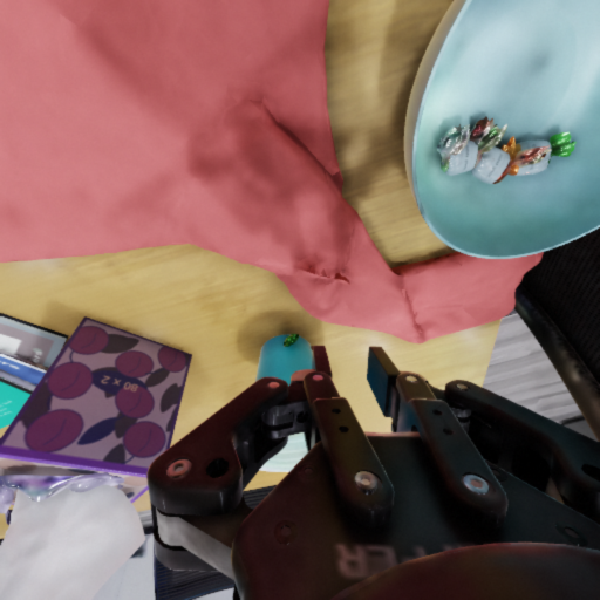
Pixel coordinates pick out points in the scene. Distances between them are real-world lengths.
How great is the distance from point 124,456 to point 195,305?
0.451ft

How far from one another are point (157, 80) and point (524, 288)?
0.522 meters

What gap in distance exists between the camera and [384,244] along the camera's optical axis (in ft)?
0.853

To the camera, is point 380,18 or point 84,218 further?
point 84,218

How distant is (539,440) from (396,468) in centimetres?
5.0

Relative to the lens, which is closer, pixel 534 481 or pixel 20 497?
pixel 534 481

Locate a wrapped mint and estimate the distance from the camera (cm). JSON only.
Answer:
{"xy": [452, 162], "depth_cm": 20.2}

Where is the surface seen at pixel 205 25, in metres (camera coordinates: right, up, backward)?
(-0.049, 0.142, -0.148)

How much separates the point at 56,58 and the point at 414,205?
241 millimetres

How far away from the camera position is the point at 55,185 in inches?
7.40

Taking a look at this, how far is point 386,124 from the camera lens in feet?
0.647

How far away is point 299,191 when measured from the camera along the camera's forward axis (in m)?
0.193

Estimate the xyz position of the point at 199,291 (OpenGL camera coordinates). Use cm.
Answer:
(-9.6, 0.8, -27.6)

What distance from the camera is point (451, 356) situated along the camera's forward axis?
0.384m

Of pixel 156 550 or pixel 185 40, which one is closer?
pixel 156 550

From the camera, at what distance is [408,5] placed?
0.160 m

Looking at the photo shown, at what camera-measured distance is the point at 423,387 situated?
0.115 meters

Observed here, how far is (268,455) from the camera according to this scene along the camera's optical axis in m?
0.110
